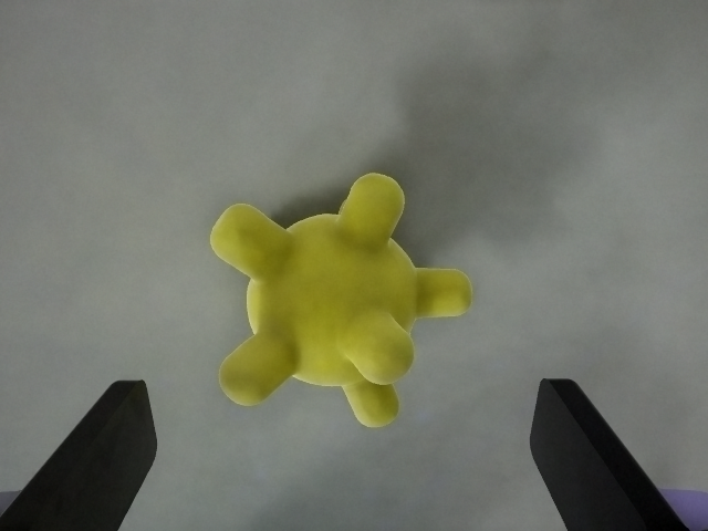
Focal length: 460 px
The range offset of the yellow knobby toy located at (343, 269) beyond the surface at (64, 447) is 3.4 centimeters.
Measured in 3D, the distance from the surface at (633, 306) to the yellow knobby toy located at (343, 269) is 14.6 centimeters.
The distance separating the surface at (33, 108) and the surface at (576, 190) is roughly 17.9 centimeters.
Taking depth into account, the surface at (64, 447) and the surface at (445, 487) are 18.1 centimeters apart.
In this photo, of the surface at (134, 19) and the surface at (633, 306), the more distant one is the surface at (633, 306).
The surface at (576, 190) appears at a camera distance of 16.8 centimeters.
